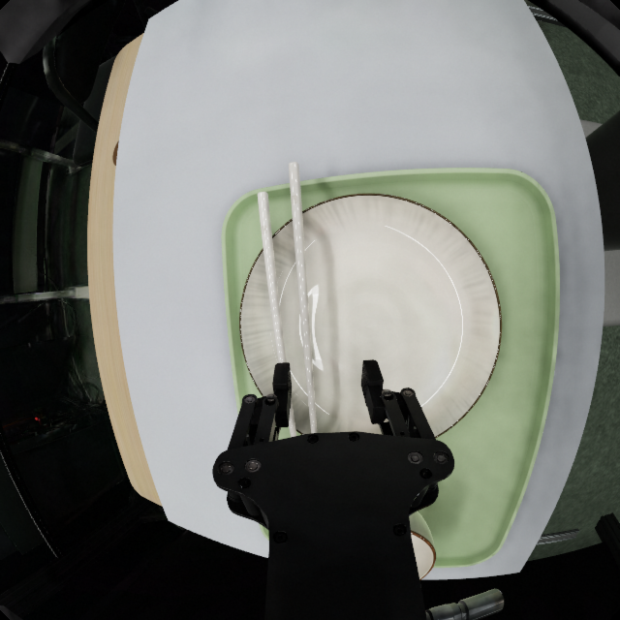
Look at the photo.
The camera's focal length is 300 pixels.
The direct distance between the white chopstick located at (x=294, y=192) and the spot at (x=175, y=481) works out to 37.0cm.
Relative to the camera, the white chopstick located at (x=294, y=192) sits at a depth of 18.2cm.
Seen from the camera, the spot at (x=408, y=77) lies at a depth of 18.4cm.
Measured from the camera, the farther of the spot at (x=140, y=53) and the spot at (x=566, y=344) is the spot at (x=140, y=53).
